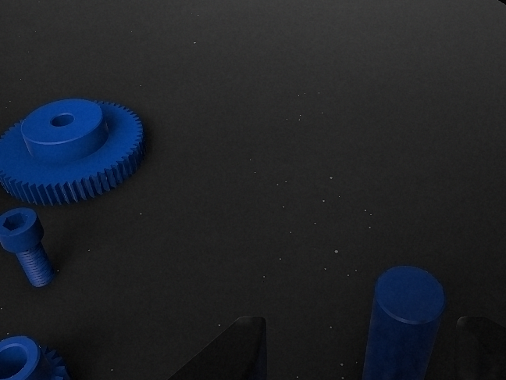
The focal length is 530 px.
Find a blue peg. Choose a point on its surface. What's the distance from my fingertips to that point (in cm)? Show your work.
Where the fingertips would meet: at (360, 348), depth ≈ 8.4 cm
Blue peg: at (416, 317), depth ≈ 11.6 cm
Ahead = object depth − fingertip depth = 11.6 − 8.4 = 3.2 cm
Right of the fingertips ≈ 1.6 cm
Down from the fingertips ≈ 0.5 cm
Distance = √(ahead² + right² + down²) = √(3.2² + 1.6² + 0.5²) = 3.6 cm
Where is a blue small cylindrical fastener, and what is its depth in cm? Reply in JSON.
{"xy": [23, 230], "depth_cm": 16.5}
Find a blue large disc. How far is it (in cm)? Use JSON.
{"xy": [48, 152], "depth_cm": 21.5}
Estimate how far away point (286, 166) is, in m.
0.233
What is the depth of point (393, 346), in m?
0.123
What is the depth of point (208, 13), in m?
0.358
